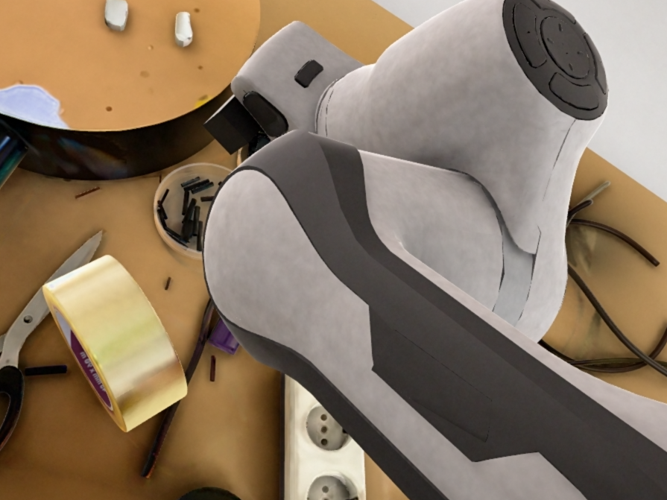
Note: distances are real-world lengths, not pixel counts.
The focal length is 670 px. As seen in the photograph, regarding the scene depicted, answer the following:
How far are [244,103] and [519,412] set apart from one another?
0.909 ft

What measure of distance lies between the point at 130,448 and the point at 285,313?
322mm

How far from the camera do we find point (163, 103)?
558mm

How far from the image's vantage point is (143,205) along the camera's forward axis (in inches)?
23.67

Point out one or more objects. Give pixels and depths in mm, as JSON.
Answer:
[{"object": "scissors", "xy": [11, 377], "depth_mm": 502}, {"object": "packing tape roll", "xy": [118, 334], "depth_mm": 430}, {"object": "small white chunk", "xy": [181, 25], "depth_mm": 587}, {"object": "clear dish", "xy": [178, 175], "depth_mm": 613}]

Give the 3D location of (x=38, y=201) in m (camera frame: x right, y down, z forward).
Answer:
(-0.252, -0.041, 0.577)

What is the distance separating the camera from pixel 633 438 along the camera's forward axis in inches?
6.55

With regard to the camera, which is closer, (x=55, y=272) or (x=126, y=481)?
(x=126, y=481)

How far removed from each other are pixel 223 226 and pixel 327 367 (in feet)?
0.252

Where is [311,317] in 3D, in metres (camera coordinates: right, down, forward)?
(-0.008, 0.024, 0.241)

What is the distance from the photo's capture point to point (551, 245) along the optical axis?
31.3cm

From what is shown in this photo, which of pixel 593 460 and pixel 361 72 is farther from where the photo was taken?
pixel 361 72

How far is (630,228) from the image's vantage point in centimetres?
74.5

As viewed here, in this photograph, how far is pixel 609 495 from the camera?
16.1 centimetres

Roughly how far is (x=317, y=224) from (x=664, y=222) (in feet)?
2.107

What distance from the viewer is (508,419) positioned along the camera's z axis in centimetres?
18.2

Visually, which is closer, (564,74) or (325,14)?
(564,74)

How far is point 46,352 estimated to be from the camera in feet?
1.727
